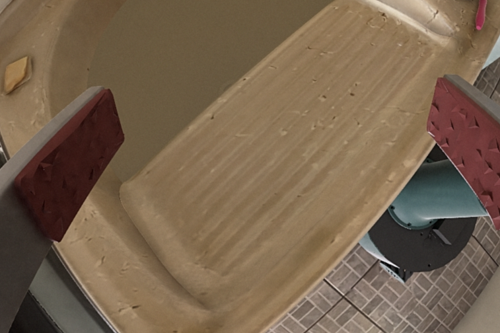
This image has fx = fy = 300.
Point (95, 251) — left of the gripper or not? Yes
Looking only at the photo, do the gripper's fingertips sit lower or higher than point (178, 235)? Higher
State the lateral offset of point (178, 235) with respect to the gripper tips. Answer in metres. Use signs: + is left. 0.104
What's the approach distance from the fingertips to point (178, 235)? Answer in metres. 0.136
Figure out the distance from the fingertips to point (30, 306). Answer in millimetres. 404
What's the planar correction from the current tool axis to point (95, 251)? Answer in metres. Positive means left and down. (0.182, 0.208)
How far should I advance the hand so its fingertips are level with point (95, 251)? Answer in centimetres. 8.5
